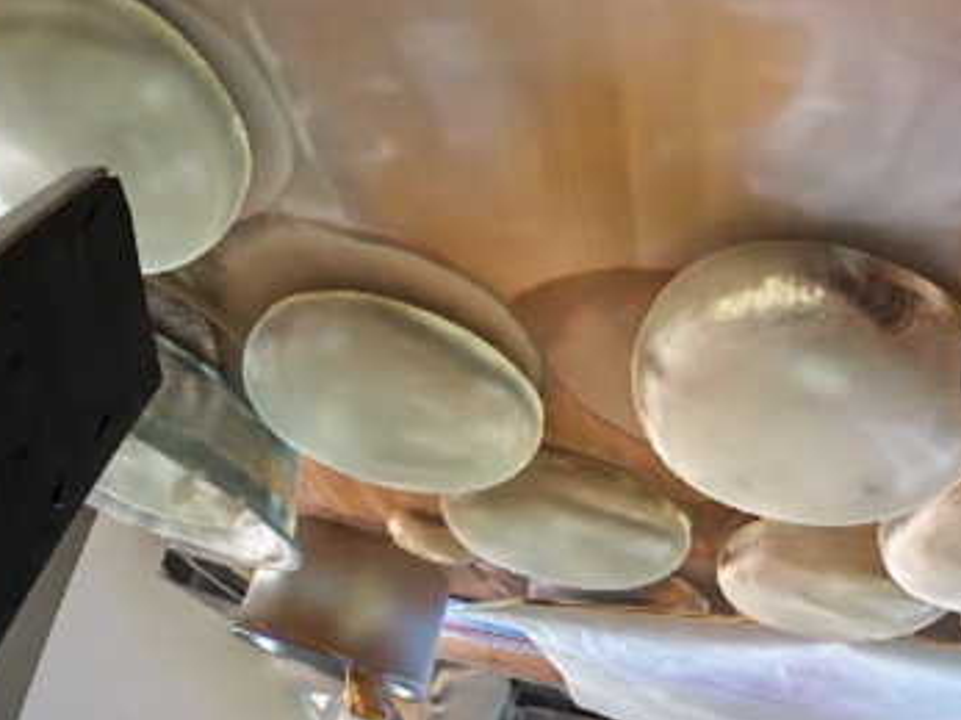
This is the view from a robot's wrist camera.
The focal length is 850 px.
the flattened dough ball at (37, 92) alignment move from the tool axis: Left: 4 in / up: 0 in.
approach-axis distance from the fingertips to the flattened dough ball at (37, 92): 3 in.
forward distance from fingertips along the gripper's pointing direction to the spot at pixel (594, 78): 3 in.
